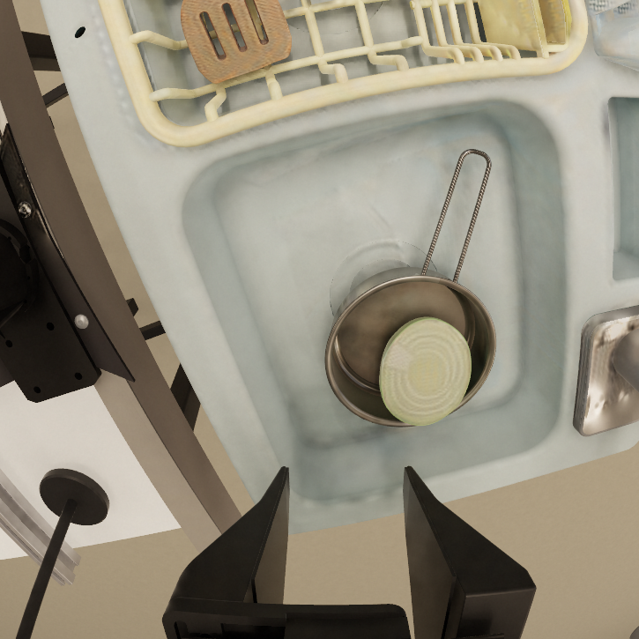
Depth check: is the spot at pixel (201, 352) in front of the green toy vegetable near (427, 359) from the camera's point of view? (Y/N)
Y
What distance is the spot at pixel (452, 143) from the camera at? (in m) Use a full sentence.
The spot at pixel (452, 143) sits 0.230 m from the camera.
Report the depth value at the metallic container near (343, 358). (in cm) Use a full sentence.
From where the picture was taken, the metallic container near (343, 358) is about 28.6 cm away.
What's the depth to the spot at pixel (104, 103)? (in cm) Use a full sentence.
From the lens, the spot at pixel (104, 103) is about 16.2 cm away.
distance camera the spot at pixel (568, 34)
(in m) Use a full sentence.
The z-distance from the camera to the spot at pixel (568, 34) is 0.148 m.
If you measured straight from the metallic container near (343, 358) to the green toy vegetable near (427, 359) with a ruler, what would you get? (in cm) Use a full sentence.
The Euclidean distance from the metallic container near (343, 358) to the green toy vegetable near (427, 359) measures 5.6 cm.
